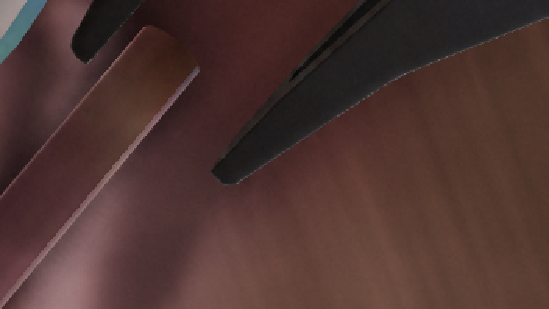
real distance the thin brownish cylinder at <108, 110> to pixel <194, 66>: 1.4 cm.
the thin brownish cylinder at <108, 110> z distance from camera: 43.2 cm.
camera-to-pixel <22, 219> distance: 42.7 cm.
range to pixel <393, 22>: 39.3 cm.
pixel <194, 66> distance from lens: 43.8 cm.
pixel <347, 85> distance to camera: 40.1 cm.
